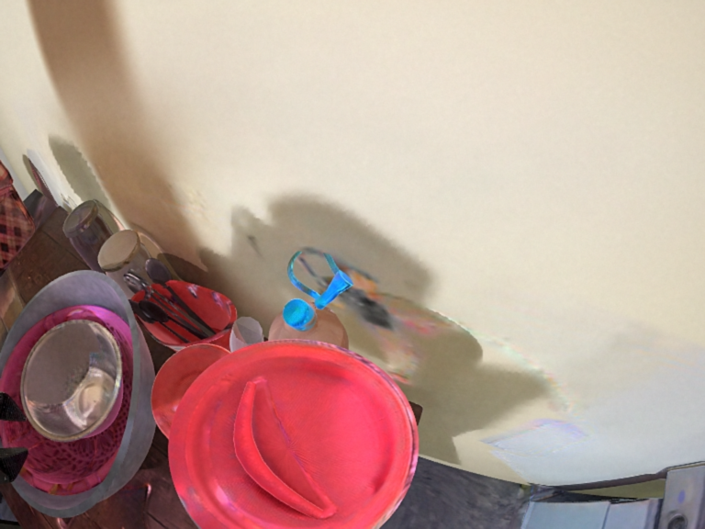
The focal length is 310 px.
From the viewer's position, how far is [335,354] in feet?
0.536

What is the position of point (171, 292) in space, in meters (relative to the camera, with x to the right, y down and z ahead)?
(-0.235, 0.036, 0.352)

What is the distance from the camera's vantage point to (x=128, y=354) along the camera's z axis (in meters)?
0.344

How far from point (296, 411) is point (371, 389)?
4.2 cm

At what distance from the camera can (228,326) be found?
305 mm

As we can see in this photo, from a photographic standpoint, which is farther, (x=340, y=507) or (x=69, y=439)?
(x=69, y=439)

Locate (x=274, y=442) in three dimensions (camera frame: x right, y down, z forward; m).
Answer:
(-0.041, 0.092, 0.139)

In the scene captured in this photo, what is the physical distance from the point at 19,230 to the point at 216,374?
109.5 centimetres

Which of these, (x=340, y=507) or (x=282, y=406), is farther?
(x=282, y=406)

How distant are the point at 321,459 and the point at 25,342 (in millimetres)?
480

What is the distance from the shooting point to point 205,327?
374mm

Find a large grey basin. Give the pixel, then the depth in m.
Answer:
(138, 436), 0.219 m

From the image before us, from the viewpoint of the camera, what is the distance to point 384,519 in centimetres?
10.9

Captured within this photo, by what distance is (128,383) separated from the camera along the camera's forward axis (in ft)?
1.130

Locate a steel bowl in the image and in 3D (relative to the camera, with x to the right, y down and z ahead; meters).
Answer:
(66,381), at (-0.433, 0.177, 0.299)

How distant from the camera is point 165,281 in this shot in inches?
13.65

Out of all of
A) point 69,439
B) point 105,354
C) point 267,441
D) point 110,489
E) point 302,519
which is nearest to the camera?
point 302,519

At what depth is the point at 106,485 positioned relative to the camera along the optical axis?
0.163 meters

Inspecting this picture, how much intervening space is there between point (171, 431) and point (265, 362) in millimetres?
69
